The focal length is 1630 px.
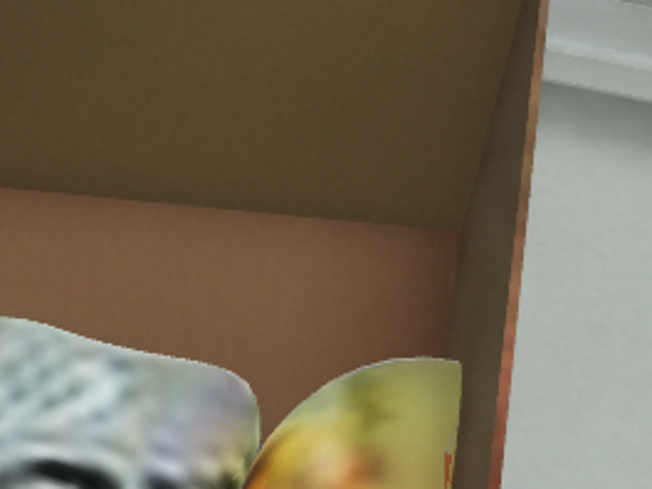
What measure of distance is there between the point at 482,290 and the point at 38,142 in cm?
17.9

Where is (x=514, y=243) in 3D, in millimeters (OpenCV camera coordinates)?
(40, 0, 351)

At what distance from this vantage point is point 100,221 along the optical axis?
1.734 ft

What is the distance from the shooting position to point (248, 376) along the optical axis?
0.49m

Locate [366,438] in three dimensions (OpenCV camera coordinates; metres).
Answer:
(0.009, 0.045, 0.378)

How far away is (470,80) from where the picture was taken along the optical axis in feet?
1.66

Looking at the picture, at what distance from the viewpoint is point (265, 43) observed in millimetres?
495

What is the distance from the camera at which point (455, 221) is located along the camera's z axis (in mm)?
545

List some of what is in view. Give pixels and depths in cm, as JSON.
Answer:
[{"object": "multicoloured ball", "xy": [391, 438], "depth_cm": 37.7}]

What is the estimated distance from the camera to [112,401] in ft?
1.26

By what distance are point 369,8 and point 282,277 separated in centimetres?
9.1

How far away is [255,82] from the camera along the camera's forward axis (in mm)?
505

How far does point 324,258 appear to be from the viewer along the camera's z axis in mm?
530
